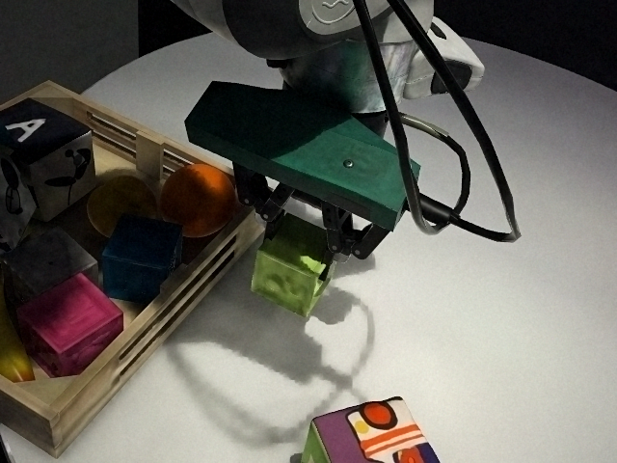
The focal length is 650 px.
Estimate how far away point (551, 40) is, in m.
1.23
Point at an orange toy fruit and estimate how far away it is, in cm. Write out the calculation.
Position in the image: (183, 202)
Opposite edges: (168, 177), (226, 222)
Apparent span = sqrt((226 - 168)^2 + (222 - 177)^2) = 73 px
Actual span: about 6.8 cm
Distance from the camera = focal length * actual span / apparent span = 650 * 6.8 / 73 = 60.5 cm
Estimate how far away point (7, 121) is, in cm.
59.0
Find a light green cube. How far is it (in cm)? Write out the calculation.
Position in the image: (281, 277)
Opposite edges: (275, 302), (313, 224)
Apparent span = sqrt((313 - 275)^2 + (302 - 224)^2) = 87 px
Actual span: about 7.3 cm
Distance from the camera = focal length * actual span / apparent span = 650 * 7.3 / 87 = 54.5 cm
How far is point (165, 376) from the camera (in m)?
0.53
